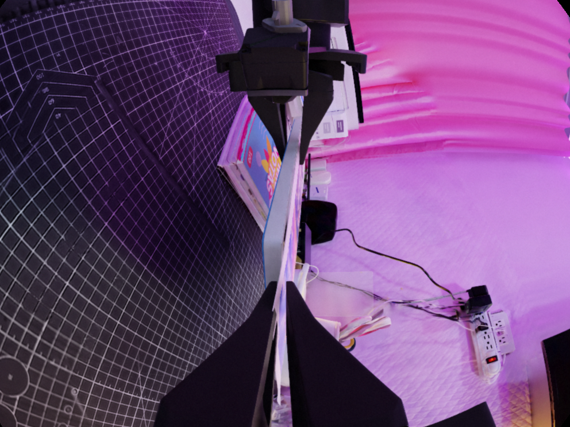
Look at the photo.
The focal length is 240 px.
The camera depth at the colourful notebook @ (240,175) is 29 cm.
The camera depth at the spot at (274,233) is 11 cm.
The camera depth at the spot at (212,175) is 27 cm.
The camera depth at the spot at (208,43) is 25 cm.
